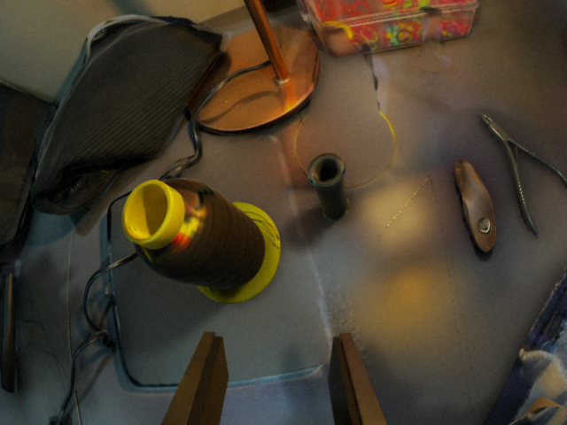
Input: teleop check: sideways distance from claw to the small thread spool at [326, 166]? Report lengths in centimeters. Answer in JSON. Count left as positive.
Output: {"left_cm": -2.6}
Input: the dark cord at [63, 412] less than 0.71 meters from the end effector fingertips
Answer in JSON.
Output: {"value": true}
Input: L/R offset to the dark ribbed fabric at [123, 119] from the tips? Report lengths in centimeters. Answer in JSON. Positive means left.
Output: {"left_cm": 13.9}
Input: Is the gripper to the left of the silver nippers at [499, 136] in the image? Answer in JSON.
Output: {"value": true}
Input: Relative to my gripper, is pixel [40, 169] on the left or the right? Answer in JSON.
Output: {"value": "left"}
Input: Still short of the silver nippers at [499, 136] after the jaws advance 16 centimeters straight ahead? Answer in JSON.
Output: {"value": false}
